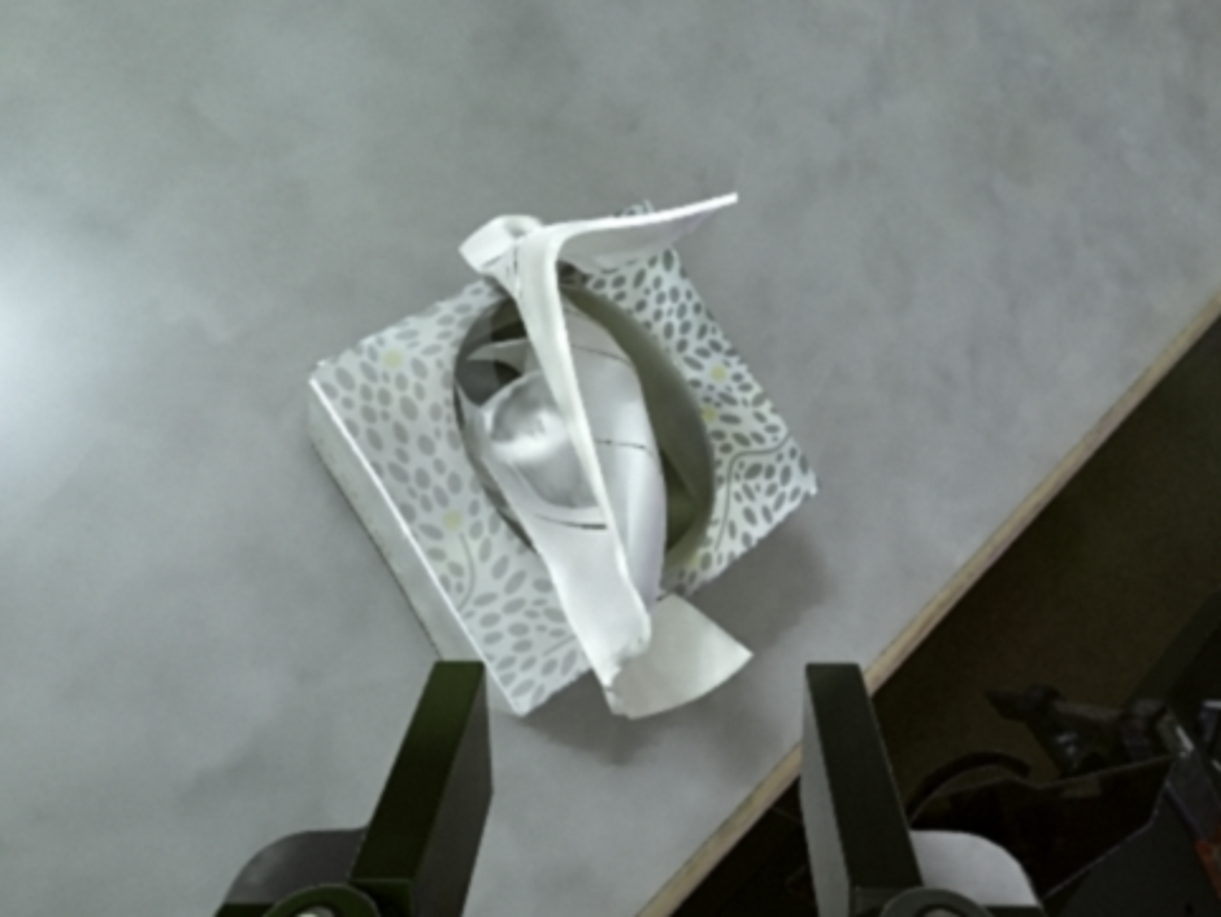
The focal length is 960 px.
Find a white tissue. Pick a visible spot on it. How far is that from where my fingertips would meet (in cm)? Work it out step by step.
Where the fingertips would meet: at (645, 726), depth ≈ 13.4 cm
White tissue: at (601, 576), depth ≈ 21.7 cm
Ahead = object depth - fingertip depth = 21.7 - 13.4 = 8.3 cm
Right of the fingertips ≈ -1.3 cm
Down from the fingertips ≈ -0.1 cm
Straight-line distance = sqrt(ahead^2 + right^2 + down^2) = sqrt(8.3^2 + (-1.3)^2 + (-0.1)^2) = 8.4 cm
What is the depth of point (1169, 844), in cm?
46.2
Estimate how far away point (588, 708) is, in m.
0.383
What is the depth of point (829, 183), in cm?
48.4
